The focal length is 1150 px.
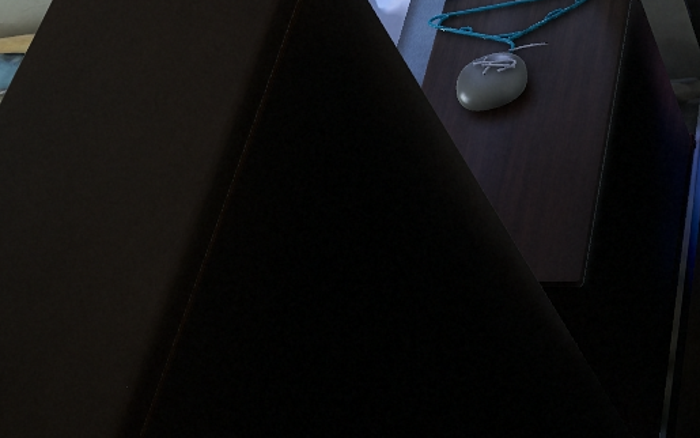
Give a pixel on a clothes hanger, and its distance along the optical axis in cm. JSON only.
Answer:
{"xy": [496, 38], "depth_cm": 277.8}

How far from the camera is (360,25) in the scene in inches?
61.12

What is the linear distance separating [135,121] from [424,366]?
1.942 feet

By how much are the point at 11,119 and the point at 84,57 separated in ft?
0.407

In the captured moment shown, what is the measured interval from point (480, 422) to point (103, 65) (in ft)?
2.764

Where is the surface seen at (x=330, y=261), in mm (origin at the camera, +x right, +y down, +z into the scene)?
(-24, 55, 1461)

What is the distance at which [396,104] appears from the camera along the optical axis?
64.43 inches

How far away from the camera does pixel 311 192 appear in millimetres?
1426

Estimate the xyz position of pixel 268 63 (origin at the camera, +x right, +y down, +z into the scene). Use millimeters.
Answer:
(-96, -184, 1350)

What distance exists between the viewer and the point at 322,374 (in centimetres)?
143.4

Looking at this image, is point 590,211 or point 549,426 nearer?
point 549,426

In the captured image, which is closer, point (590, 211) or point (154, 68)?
point (154, 68)

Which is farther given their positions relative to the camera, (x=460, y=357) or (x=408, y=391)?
(x=460, y=357)

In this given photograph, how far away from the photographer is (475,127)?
2658 mm

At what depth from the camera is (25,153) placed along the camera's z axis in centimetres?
142.4

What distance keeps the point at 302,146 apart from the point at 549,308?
903 mm

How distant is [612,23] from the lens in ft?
8.705

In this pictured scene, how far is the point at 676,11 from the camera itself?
10.376ft
